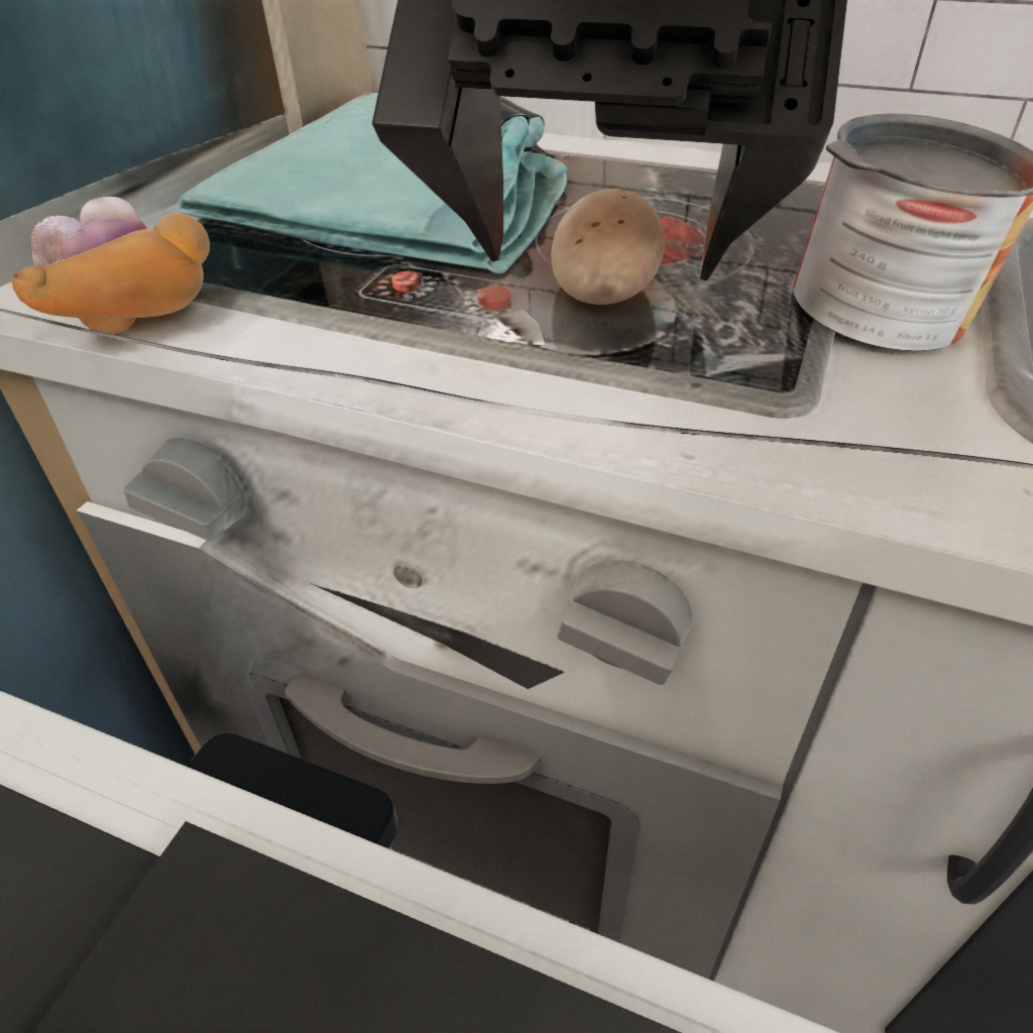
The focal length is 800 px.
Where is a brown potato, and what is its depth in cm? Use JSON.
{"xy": [614, 257], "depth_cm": 27.1}
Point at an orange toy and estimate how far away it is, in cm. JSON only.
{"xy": [84, 287], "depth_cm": 26.9}
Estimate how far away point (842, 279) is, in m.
0.27
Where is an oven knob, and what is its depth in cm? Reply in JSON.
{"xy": [204, 489], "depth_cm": 30.8}
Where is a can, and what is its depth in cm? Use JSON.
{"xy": [864, 253], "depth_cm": 26.0}
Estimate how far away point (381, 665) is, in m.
0.35
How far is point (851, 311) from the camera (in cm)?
27.2
